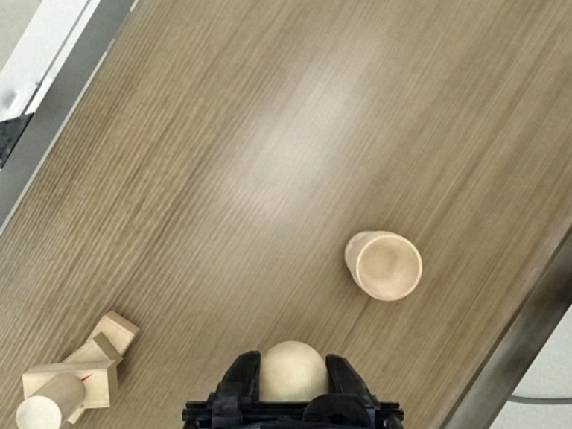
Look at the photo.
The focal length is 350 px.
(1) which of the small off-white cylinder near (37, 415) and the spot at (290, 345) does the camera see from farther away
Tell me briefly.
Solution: The small off-white cylinder near (37, 415).
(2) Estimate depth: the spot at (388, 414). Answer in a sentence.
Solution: The camera is 157mm from the spot at (388, 414).
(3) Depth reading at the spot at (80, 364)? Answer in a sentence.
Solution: I'd estimate 266mm.
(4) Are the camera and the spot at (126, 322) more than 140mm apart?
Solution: yes
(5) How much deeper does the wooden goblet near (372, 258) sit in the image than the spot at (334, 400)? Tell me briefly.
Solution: 123mm.
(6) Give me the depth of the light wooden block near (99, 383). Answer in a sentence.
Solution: That's 257mm.
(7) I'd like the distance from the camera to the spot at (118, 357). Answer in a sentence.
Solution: I'd say 280mm.
